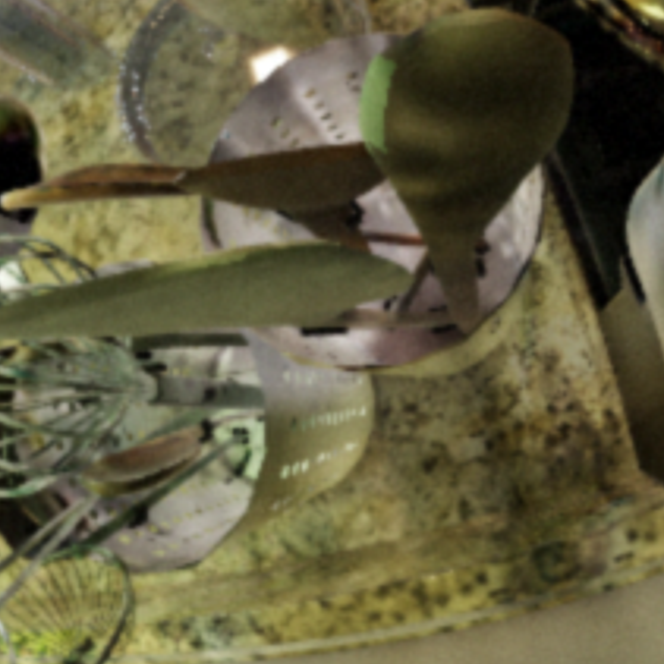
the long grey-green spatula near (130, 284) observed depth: 0.068 meters
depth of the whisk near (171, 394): 0.239 meters
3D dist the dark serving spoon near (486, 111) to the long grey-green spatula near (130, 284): 0.085 meters
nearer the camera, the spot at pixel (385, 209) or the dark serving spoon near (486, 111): the dark serving spoon near (486, 111)
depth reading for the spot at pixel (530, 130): 0.126 meters
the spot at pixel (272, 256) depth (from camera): 0.068 meters
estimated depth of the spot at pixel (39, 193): 0.167 meters
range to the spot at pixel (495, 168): 0.137 meters
